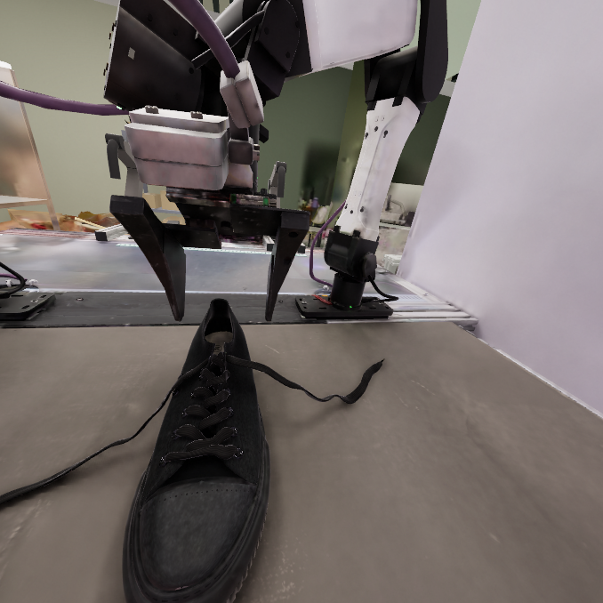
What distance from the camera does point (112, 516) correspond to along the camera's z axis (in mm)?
158

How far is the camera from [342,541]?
0.167m

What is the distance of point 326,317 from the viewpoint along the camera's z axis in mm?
455

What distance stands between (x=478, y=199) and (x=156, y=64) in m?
0.637

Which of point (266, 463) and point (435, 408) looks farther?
point (435, 408)

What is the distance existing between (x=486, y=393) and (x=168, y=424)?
0.383 m

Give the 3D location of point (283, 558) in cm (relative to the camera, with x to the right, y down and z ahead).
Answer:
(-1.3, 16.8, 15.5)

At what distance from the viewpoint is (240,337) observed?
0.914 feet

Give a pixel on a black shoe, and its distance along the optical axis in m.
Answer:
(193,494), 0.139 m

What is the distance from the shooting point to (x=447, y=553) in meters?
0.171

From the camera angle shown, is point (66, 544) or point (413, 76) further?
point (413, 76)

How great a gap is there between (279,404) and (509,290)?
512mm

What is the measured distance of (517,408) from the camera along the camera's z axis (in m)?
0.310

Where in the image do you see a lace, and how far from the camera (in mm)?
(348,399), 274 mm

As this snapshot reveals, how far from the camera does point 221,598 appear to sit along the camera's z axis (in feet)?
0.381

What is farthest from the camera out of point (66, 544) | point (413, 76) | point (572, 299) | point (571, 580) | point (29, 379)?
point (572, 299)

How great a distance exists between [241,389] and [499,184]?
2.096 ft

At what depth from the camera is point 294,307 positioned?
0.476m

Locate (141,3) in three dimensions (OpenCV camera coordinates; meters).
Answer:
(-0.105, -0.195, 0.144)
